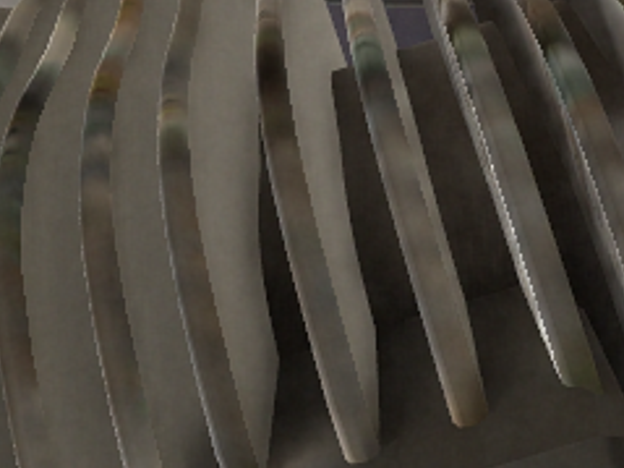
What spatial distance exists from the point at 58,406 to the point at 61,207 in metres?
0.023

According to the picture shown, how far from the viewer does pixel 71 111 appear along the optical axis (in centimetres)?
13.8

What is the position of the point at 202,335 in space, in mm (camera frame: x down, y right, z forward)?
(8, -8, 103)

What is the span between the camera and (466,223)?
0.126 metres

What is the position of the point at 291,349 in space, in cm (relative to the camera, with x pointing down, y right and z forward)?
(1.0, -0.2, 12.4)

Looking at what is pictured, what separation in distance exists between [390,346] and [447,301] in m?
0.017

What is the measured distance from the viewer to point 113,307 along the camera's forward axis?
0.104 meters

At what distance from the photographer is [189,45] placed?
13.3cm

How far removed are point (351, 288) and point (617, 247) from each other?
2.2 cm

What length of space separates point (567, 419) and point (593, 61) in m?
0.060

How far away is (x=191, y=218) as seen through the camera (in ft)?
0.355

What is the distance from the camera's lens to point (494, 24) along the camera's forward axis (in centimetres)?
16.6

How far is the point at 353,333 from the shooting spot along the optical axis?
0.351 ft

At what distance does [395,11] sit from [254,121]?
0.814 m

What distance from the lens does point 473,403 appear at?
100 mm

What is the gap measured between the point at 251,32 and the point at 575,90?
0.262ft

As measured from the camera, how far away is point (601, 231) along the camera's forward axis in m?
0.112

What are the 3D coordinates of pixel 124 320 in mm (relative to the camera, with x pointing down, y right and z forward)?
(6, -14, 104)
